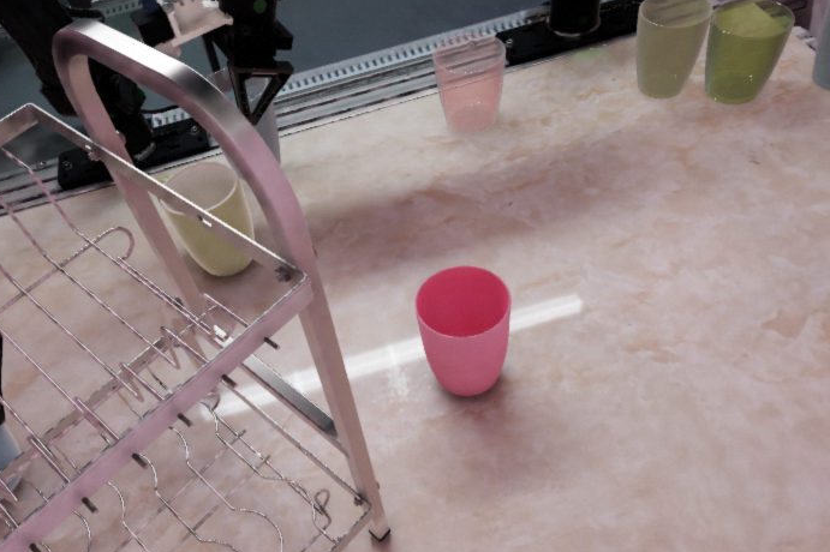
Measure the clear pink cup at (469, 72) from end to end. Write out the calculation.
Actual size ≈ 11.4 cm
Edge pixels: (469, 33), (469, 134)
Apparent size = 134 - 33 = 101 px
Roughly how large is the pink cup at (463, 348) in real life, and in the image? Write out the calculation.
Actual size ≈ 11.6 cm
Edge pixels: (463, 265), (463, 395)
Apparent size = 395 - 265 = 130 px
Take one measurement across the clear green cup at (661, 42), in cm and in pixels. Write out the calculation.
Actual size ≈ 7.2 cm
Edge pixels: (636, 36), (700, 52)
Apparent size = √((700 - 636)² + (52 - 36)²) = 66 px
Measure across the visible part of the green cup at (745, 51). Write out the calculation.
Actual size ≈ 8.0 cm
Edge pixels: (708, 35), (776, 64)
Apparent size = √((776 - 708)² + (64 - 35)²) = 74 px
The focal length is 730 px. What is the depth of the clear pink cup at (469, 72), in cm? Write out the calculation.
Distance from the camera = focal length · actual size / apparent size = 730 · 11.4 / 101 = 82.4 cm
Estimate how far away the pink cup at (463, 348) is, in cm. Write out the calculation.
Distance from the camera = focal length · actual size / apparent size = 730 · 11.6 / 130 = 65.1 cm
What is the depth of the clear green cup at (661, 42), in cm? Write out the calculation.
Distance from the camera = focal length · actual size / apparent size = 730 · 7.2 / 66 = 79.6 cm
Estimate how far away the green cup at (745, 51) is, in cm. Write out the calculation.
Distance from the camera = focal length · actual size / apparent size = 730 · 8.0 / 74 = 78.9 cm
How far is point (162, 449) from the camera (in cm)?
67.4
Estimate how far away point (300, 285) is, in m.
0.314
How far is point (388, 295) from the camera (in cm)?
74.8
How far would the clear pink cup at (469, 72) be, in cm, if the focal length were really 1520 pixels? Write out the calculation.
Distance from the camera = focal length · actual size / apparent size = 1520 · 11.4 / 101 = 171.6 cm
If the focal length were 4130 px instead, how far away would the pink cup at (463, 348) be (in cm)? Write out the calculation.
Distance from the camera = focal length · actual size / apparent size = 4130 · 11.6 / 130 = 368.5 cm
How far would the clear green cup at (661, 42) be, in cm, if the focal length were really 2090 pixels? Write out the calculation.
Distance from the camera = focal length · actual size / apparent size = 2090 · 7.2 / 66 = 228.0 cm
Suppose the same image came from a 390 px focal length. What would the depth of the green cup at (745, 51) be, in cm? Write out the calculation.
Distance from the camera = focal length · actual size / apparent size = 390 · 8.0 / 74 = 42.2 cm
